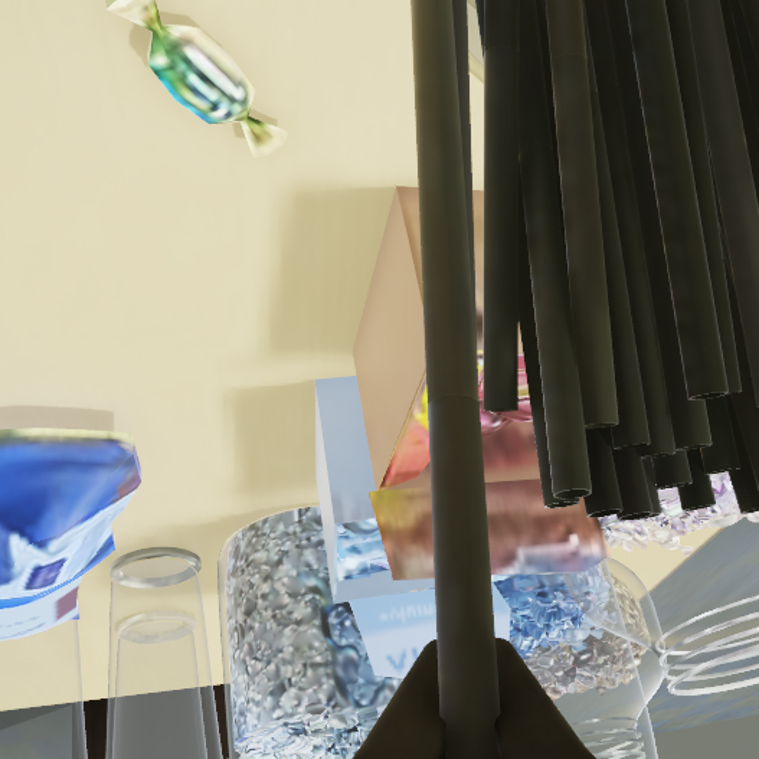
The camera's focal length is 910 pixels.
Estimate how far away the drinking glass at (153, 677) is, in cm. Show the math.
Real size ≈ 6.0 cm
Edges: (108, 677), (211, 677)
Apparent size = 211 − 108 = 103 px
Distance = focal length × real size / apparent size = 910 × 6.0 / 103 = 53.0 cm
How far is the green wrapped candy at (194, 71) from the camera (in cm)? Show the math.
Real size ≈ 2.0 cm
Edges: (171, 95), (218, 47)
Apparent size = √((218 − 171)² + (95 − 47)²) = 67 px
Distance = focal length × real size / apparent size = 910 × 2.0 / 67 = 27.2 cm
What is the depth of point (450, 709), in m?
0.085
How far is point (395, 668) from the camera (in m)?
0.482
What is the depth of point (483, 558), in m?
0.091
